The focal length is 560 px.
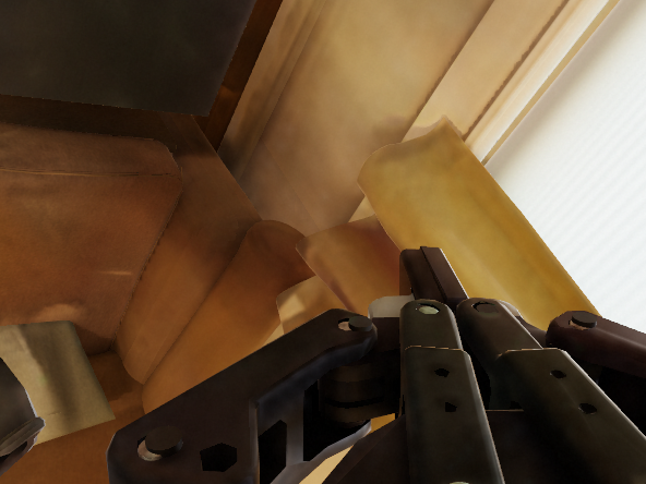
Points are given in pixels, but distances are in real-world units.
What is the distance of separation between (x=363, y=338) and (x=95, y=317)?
4.447 ft

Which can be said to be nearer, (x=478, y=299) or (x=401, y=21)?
(x=478, y=299)

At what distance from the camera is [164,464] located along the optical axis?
0.079m

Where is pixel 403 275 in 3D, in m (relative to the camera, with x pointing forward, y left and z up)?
(0.160, -0.023, -0.010)

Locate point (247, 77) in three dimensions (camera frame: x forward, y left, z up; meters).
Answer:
(1.626, 0.220, 0.476)

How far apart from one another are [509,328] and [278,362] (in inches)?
1.88

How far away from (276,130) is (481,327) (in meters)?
1.490

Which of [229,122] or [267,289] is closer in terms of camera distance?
[267,289]

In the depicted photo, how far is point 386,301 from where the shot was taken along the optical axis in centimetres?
13.8

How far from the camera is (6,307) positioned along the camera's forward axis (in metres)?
1.157

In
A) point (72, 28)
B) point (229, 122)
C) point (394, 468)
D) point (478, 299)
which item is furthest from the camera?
point (229, 122)

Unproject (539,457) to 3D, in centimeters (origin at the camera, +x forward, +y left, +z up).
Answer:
(8.4, -3.3, -3.3)

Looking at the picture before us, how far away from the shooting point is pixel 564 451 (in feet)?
0.262

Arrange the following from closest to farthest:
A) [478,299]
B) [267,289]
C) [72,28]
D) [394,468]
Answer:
[394,468] → [478,299] → [72,28] → [267,289]

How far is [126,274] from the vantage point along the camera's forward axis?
127.6cm

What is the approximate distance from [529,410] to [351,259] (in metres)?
0.914

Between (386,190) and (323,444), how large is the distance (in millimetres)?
814

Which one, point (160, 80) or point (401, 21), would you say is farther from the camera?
point (401, 21)

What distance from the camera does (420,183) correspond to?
3.036ft

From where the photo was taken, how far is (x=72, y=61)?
2.756ft

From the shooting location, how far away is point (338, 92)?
1355mm

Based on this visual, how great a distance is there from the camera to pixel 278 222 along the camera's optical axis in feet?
4.162

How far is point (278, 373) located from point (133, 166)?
104.5 centimetres
